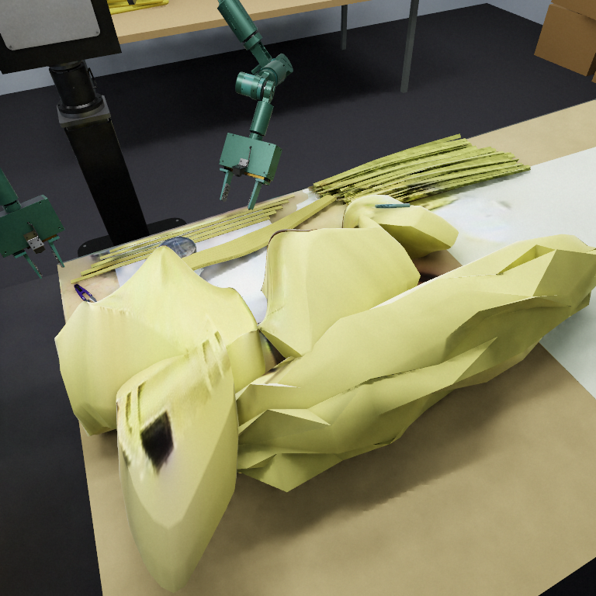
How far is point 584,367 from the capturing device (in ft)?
3.454

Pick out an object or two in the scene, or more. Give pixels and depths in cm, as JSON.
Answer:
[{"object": "yellow bag", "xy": [160, 388], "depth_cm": 84.6}, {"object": "yellow strap", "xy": [195, 233], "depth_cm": 142.5}]

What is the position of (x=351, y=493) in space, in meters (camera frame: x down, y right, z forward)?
(0.367, 0.101, 0.883)

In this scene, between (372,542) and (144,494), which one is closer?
(144,494)

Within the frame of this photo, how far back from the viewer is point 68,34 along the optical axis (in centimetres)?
126.4

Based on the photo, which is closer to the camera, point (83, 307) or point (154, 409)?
point (154, 409)

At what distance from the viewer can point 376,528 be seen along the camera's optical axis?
0.839m

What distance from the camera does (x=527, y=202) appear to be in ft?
4.847

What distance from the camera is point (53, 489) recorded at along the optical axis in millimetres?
1668

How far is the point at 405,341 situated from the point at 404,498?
29.2cm

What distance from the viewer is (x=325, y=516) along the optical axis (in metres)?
0.857

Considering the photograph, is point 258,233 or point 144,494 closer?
point 144,494

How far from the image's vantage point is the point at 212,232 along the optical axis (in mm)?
1425

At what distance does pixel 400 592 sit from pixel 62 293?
1.076 m

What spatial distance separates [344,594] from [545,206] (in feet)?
4.087

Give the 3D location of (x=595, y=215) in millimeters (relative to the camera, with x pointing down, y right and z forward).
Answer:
(-250, 899, 1422)

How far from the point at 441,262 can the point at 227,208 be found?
5.720 feet

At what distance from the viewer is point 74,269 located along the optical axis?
1.346 meters
